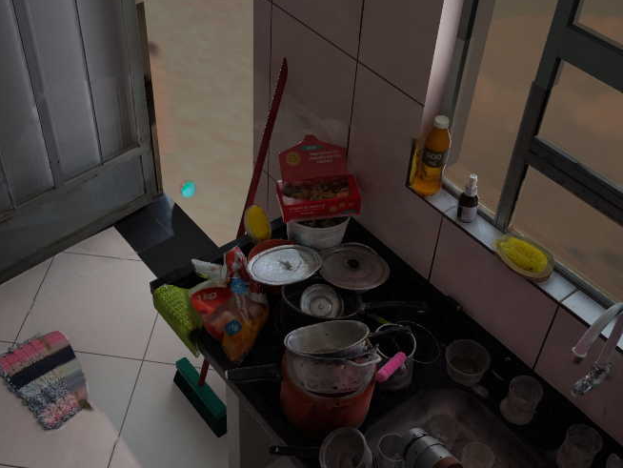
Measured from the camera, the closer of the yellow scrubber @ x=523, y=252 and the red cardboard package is the yellow scrubber.
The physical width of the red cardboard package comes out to 19 centimeters.
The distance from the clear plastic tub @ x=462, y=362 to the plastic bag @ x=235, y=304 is 57 centimeters.
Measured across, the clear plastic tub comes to 10 centimeters.
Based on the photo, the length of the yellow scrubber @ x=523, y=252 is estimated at 14 centimeters.
